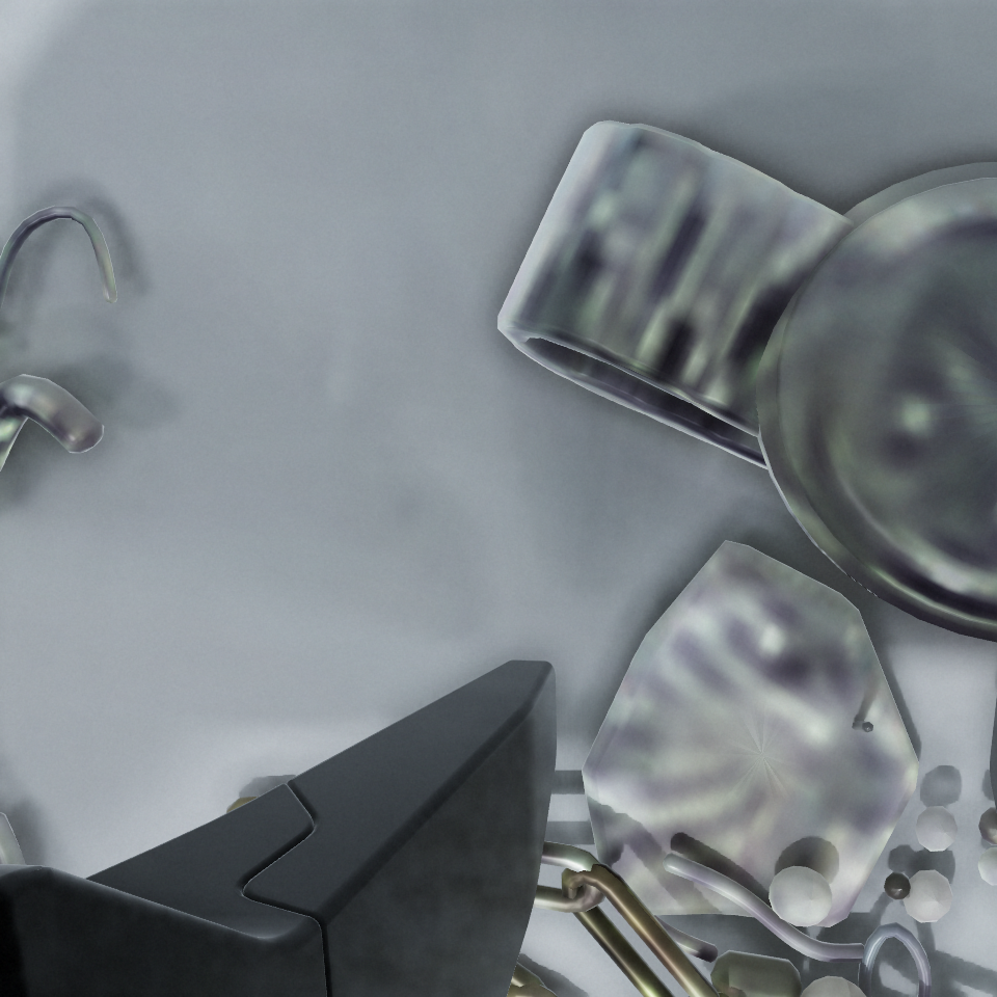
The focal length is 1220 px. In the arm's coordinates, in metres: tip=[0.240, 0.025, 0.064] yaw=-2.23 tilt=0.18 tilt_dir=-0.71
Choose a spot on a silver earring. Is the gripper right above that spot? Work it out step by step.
Silver earring: pixel (65, 420)
Going straight down, the gripper lands at: (768, 705)
Offset right in the image ≈ -0.066 m
Offset up in the image ≈ 0.027 m
Image right, in the arm's axes = (cos(yaw), sin(yaw)) = (cos(-2.23), sin(-2.23)) = (-0.612, -0.790)
Image up, in the arm's axes = (-sin(yaw), cos(yaw)) = (0.790, -0.612)
Move = offset right * image right + offset up * image up = -0.066 * (-0.612, -0.790) + 0.027 * (0.790, -0.612) = (0.062, 0.036) m
Goal = tip + move = (0.240, 0.025) + (0.062, 0.036) = (0.302, 0.061) m
Distance to move = sqrt(0.062^2 + 0.036^2) = 0.072 m
Lined up (within 0.02 m)? 0.072 >= 0.02, so no
